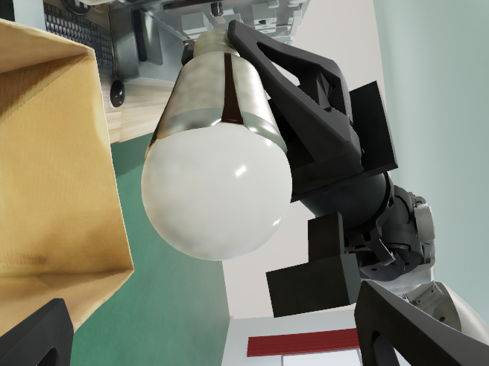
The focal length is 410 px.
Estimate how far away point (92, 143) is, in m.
0.519
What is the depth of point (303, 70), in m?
0.212
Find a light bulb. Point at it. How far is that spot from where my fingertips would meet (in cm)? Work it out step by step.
Where the fingertips would meet: at (212, 308), depth: about 11.5 cm
Light bulb: at (210, 182), depth: about 13.3 cm
Ahead = object depth - fingertip depth = 13.3 - 11.5 = 1.8 cm
Right of the fingertips: about 0.0 cm
Down from the fingertips: about -3.7 cm
Straight-line distance = sqrt(ahead^2 + right^2 + down^2) = sqrt(1.8^2 + 0.0^2 + (-3.7)^2) = 4.1 cm
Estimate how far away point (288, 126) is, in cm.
24.8
